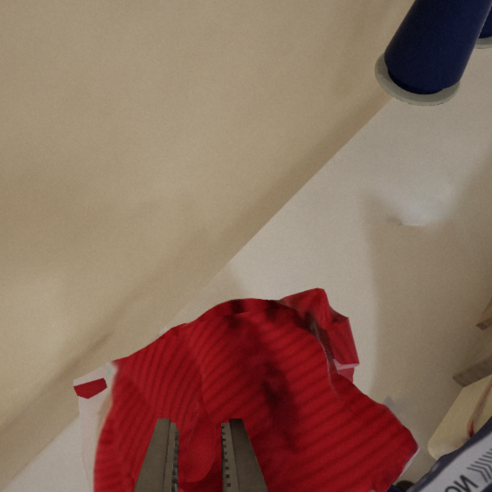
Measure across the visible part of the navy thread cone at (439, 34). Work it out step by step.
Real size ~ 6.6 cm
Edges: (403, 19), (473, 48)
Size in the image = sqrt((473 - 403)**2 + (48 - 19)**2) = 76 px
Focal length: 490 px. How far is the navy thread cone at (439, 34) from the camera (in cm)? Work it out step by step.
Distance from the camera = focal length * real size / size in the image = 490 * 6.6 / 76 = 42.6 cm
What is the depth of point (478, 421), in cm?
38.8
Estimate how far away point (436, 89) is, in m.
0.46
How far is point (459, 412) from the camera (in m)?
0.44
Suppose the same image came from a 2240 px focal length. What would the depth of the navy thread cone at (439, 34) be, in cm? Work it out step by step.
Distance from the camera = focal length * real size / size in the image = 2240 * 6.6 / 76 = 194.5 cm
